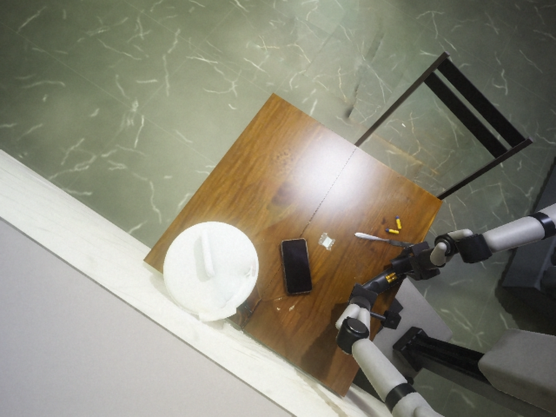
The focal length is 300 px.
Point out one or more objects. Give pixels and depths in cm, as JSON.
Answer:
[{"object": "white rice cooker", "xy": [228, 274], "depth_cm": 69.9}, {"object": "black phone", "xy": [299, 259], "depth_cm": 94.9}, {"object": "silver knife", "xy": [397, 243], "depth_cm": 100.8}]

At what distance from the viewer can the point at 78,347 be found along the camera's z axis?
284 mm

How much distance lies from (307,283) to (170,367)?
24.03 inches

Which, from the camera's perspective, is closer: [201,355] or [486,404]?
[201,355]

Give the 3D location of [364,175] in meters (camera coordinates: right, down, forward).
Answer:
(0.306, -0.115, 1.056)

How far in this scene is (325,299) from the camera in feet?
3.087

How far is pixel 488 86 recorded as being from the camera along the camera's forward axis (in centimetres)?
217.5

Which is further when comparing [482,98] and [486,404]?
[486,404]

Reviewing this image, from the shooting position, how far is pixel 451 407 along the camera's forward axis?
1.628m

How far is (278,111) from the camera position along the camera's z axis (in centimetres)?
107.9

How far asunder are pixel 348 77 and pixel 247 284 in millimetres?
1819

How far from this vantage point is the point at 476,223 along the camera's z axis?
6.248ft

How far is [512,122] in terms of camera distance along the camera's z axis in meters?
2.124

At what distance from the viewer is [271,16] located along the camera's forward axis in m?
2.105

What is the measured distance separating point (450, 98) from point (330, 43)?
1.242 meters

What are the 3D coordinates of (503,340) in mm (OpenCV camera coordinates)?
(645, 379, 853)

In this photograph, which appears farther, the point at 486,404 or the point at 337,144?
the point at 486,404

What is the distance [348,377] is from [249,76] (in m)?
1.794
